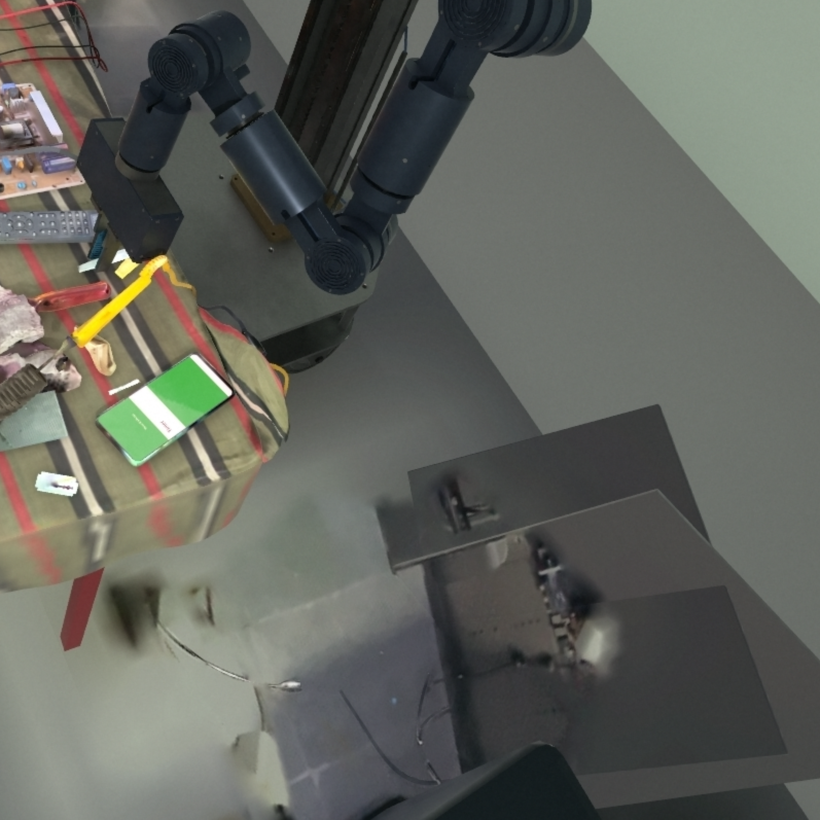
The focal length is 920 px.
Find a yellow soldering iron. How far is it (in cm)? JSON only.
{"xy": [131, 291], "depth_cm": 101.3}
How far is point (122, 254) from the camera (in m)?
1.177
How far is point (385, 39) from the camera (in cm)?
150.9
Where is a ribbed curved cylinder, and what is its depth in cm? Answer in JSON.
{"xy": [22, 414], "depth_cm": 101.4}
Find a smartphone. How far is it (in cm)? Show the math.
Pixel: (146, 436)
Endpoints: (147, 382), (184, 434)
Size in the image = sqrt((184 - 147)^2 + (434 - 382)^2) = 64 px
Real size ≈ 7.7 cm
Depth = focal length * real size / size in the image = 920 * 7.7 / 64 = 110.7 cm
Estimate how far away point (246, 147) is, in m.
0.973
